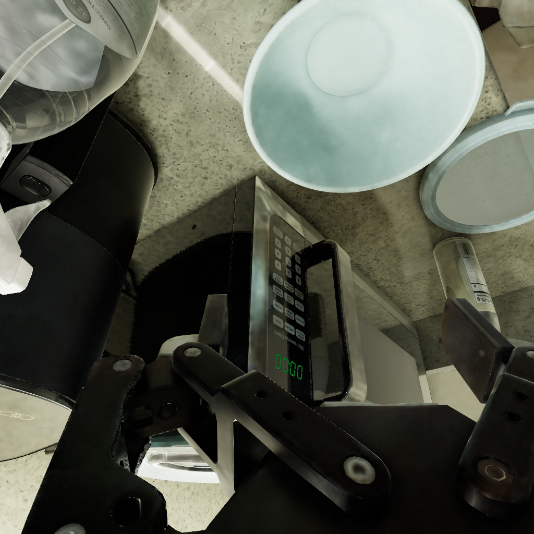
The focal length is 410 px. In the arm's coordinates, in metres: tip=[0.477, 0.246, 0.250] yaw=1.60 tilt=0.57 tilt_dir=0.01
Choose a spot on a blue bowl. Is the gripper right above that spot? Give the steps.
Blue bowl: at (352, 108)
Going straight down, the gripper lands at: (303, 19)
Offset right in the image ≈ 0.058 m
Offset up in the image ≈ -0.086 m
Image right, in the arm's axes = (cos(yaw), sin(yaw)) = (cos(1.60), sin(1.60)) = (-0.029, 1.000)
Image up, in the arm's axes = (-sin(yaw), cos(yaw)) = (-1.000, -0.029)
Move = offset right * image right + offset up * image up = 0.058 * (-0.029, 1.000) + (-0.086) * (-1.000, -0.029) = (0.084, 0.060) m
Goal = tip + move = (0.477, 0.246) + (0.084, 0.060) = (0.561, 0.306) m
Distance to move = sqrt(0.084^2 + 0.060^2) = 0.103 m
Lined up (within 0.02 m)? 0.103 >= 0.02, so no
